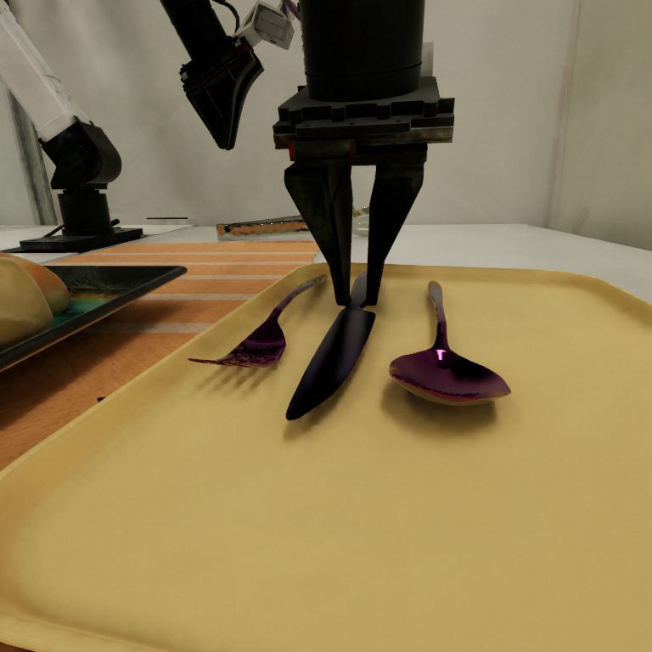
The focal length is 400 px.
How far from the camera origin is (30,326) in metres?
0.163

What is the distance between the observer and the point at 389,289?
29.5 cm

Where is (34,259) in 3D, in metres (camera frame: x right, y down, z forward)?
(-0.344, -0.079, 0.477)

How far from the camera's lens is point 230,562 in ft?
0.267

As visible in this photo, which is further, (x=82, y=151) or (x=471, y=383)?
(x=82, y=151)

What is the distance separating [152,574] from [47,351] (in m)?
0.160

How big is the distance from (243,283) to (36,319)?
177 millimetres

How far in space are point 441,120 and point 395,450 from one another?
137 mm

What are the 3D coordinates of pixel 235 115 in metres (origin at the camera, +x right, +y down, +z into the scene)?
(-0.129, -0.299, 0.576)

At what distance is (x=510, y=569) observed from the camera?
0.080 metres

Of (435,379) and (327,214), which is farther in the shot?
(327,214)

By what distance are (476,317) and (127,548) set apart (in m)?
0.203

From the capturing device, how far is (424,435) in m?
0.123

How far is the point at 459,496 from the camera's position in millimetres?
99

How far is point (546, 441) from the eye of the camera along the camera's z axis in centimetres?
12.0

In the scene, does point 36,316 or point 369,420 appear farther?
point 36,316

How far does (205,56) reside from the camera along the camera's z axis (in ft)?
1.682
